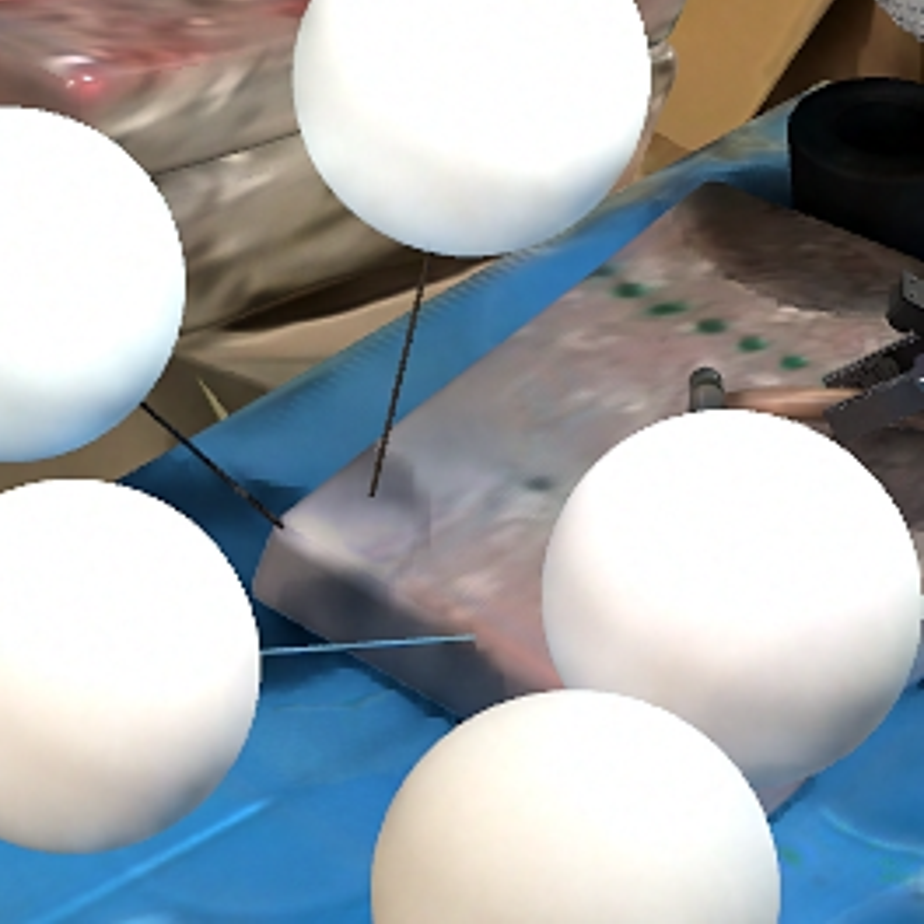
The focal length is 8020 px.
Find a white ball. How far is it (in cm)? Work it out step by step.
Pixel: (701, 579)
Opposite edges: (571, 496), (909, 677)
Apparent size = sqrt((909 - 571)^2 + (677 - 496)^2) = 383 px
Physical size ≈ 19.7 cm
Depth = focal length * physical size / apparent size = 8020 * 19.7 / 383 = 412.5 cm
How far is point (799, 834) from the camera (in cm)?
442.5
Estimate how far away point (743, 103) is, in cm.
522.3
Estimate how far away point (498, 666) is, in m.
4.474
